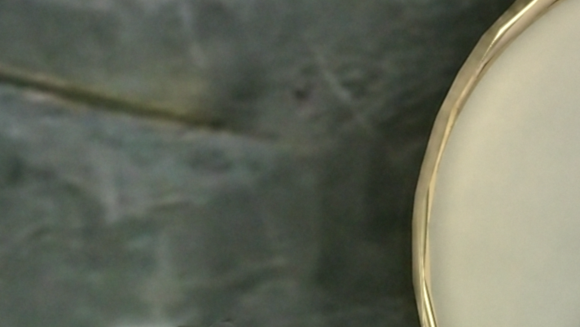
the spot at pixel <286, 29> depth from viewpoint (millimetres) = 161
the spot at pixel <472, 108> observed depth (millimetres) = 157
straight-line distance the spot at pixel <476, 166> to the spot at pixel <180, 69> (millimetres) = 42
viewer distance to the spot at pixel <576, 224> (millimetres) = 154
